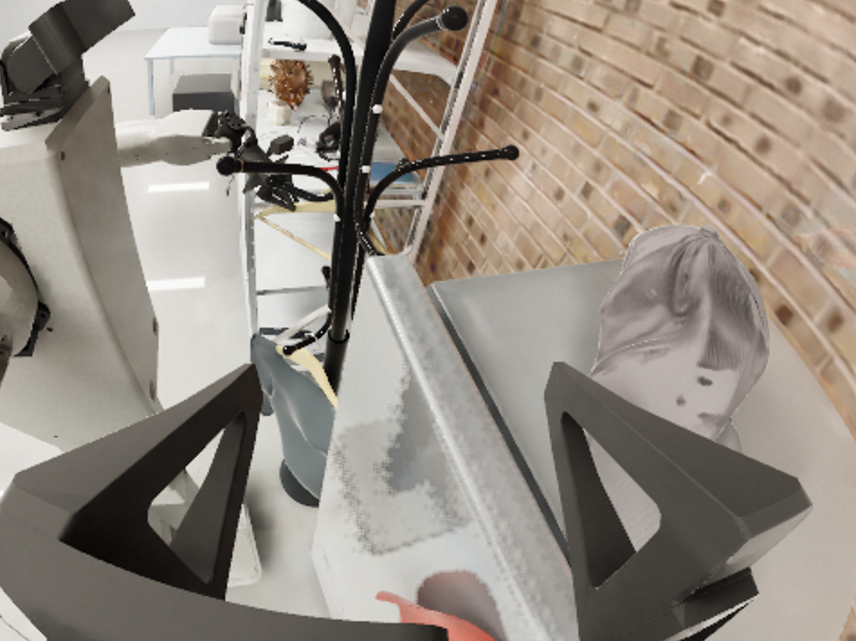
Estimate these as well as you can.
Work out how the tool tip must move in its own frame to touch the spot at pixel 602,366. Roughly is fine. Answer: Right 5 in / down 3 in / forward 4 in.
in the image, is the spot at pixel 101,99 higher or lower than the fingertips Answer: Higher.
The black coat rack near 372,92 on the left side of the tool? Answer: Yes.
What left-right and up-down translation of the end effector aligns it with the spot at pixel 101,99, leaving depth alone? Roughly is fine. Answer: Left 12 in / up 3 in.
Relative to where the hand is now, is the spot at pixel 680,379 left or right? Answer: Right.
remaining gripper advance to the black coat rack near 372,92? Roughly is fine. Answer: 17 in.
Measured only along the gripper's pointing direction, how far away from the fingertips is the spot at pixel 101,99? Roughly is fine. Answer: 10 in.
